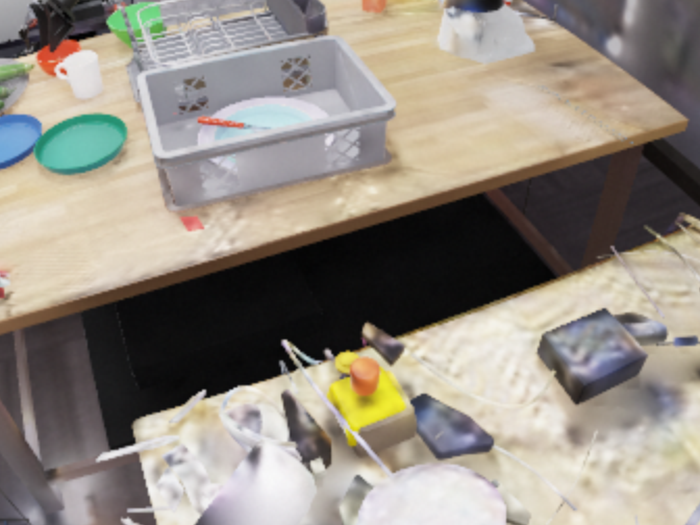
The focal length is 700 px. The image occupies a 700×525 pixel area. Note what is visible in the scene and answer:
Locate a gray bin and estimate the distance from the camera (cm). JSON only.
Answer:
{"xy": [353, 126], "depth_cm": 109.5}

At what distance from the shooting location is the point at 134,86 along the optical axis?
4.462 ft

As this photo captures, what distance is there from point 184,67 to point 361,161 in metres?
0.375

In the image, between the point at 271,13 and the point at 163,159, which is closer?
the point at 163,159

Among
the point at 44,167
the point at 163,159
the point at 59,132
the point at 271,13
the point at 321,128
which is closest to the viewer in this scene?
the point at 163,159

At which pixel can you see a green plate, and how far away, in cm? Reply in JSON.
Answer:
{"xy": [69, 146], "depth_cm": 123.6}

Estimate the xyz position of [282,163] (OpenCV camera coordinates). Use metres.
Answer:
(-0.109, -0.160, 1.110)

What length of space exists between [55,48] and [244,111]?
54.4cm

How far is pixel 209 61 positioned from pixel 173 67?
0.067 m

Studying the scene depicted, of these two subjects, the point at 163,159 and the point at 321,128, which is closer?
the point at 163,159

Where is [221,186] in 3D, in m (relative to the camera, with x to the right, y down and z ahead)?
(-0.213, -0.127, 1.138)

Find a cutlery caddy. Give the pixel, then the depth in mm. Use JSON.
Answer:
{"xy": [307, 5], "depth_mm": 1363}

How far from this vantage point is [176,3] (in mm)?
1450

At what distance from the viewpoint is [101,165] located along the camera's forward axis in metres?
1.184

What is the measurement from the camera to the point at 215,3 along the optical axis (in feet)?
4.874

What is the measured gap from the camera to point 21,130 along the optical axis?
128.8 centimetres

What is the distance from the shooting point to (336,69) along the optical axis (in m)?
1.320

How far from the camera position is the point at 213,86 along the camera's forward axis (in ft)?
4.138

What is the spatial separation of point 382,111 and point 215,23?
1.945ft

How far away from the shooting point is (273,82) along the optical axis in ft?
4.269

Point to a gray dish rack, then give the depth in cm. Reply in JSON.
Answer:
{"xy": [186, 48], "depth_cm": 145.8}
